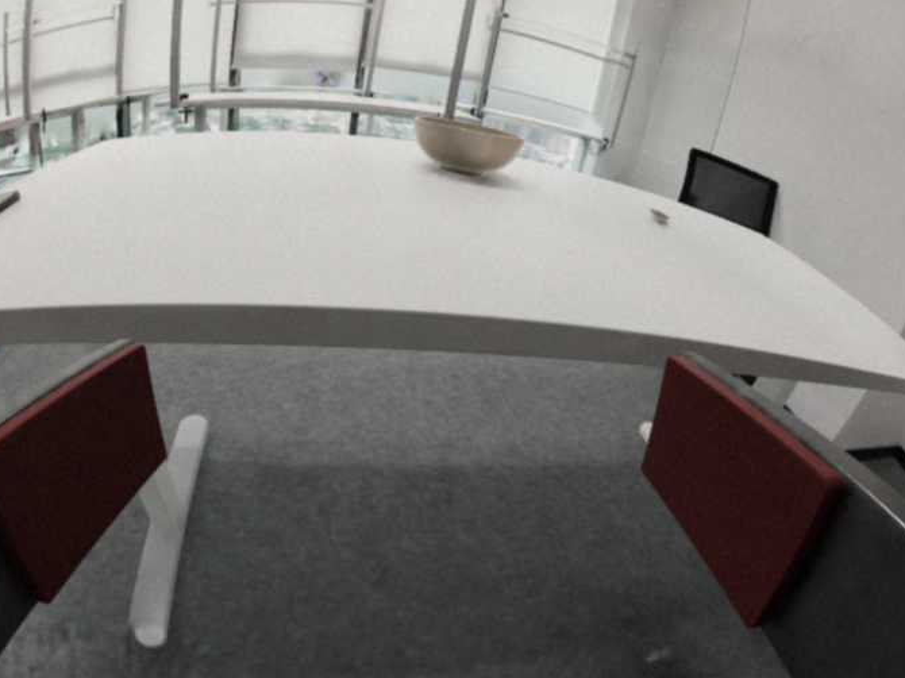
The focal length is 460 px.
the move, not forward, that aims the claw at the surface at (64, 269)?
left 221 millimetres and up 18 millimetres

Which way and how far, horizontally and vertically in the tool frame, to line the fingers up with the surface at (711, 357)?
right 213 millimetres and down 53 millimetres

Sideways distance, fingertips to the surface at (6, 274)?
left 271 millimetres

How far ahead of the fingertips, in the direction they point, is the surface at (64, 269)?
roughly 167 millimetres

